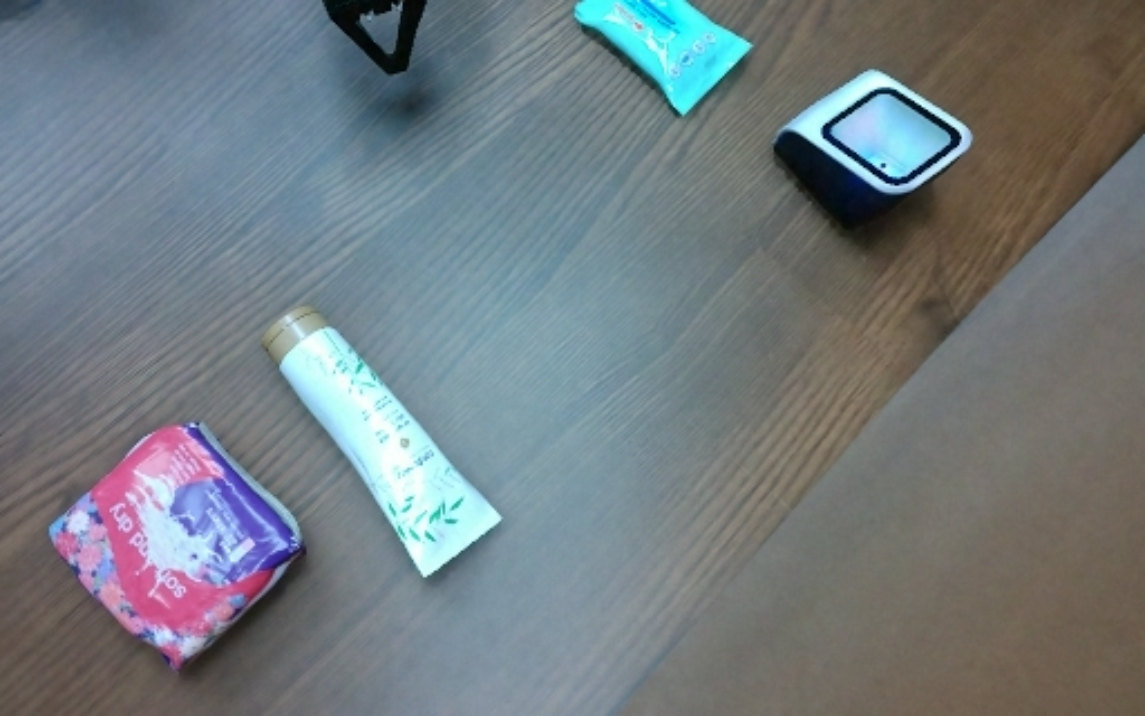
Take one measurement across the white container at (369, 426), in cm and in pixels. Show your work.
Real size ~ 20.4 cm
Opposite edges: (284, 317), (463, 548)
Apparent size = sqrt((463 - 284)**2 + (548 - 317)**2) = 292 px
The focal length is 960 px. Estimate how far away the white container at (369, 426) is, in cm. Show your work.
Depth = focal length * real size / apparent size = 960 * 20.4 / 292 = 67.1 cm
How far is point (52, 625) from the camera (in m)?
0.652
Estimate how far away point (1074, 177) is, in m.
0.795
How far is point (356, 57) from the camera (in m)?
0.781
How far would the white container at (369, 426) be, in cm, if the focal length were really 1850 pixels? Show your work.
Depth = focal length * real size / apparent size = 1850 * 20.4 / 292 = 129.2 cm
